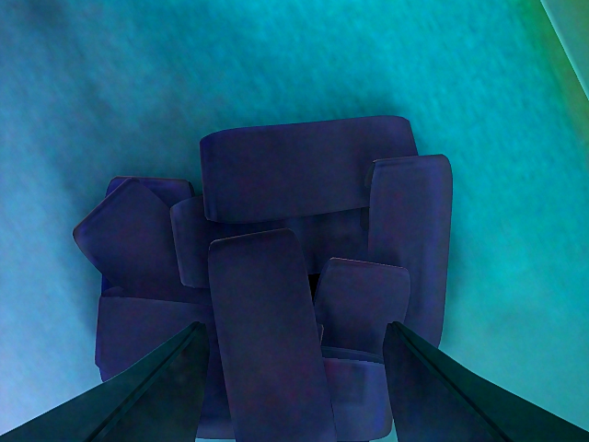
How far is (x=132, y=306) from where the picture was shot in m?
0.142

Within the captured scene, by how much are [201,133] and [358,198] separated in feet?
0.181

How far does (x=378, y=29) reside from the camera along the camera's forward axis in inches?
6.44

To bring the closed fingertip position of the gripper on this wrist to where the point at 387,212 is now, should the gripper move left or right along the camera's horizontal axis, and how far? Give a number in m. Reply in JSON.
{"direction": "right", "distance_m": 0.027}

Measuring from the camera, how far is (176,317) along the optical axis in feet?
0.471

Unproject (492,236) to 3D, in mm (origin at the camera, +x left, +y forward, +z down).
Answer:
(-70, 175, 5)

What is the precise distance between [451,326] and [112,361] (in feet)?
0.372

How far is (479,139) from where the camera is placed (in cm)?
17.1

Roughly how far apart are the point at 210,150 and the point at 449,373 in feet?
0.289

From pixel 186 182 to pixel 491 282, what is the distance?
0.364 ft

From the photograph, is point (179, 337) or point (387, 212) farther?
point (387, 212)

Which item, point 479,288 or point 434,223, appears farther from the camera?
point 479,288

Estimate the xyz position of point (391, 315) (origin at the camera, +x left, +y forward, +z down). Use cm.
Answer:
(-2.9, 15.0, 2.8)

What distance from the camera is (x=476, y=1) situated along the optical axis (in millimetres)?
166

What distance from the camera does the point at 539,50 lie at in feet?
0.557

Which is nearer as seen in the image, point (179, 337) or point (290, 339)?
point (179, 337)

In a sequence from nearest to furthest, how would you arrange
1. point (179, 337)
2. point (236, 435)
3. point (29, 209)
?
point (179, 337), point (236, 435), point (29, 209)

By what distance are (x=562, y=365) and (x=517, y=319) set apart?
0.026 m

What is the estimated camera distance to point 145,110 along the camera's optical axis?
0.522 feet

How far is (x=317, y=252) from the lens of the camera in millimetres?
153

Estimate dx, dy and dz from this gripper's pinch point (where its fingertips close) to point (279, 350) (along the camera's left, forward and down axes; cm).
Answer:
(0.5, 1.6, 0.8)

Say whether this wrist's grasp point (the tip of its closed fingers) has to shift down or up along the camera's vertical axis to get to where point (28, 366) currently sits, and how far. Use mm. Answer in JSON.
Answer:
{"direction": "down", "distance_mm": 20}

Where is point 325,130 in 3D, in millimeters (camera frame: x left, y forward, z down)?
(-9, 149, -27)

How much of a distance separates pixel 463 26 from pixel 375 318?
0.330 feet

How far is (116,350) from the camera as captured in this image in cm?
14.6

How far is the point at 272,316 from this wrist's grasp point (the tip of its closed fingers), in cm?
1.8

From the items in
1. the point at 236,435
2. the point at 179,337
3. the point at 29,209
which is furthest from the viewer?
the point at 29,209
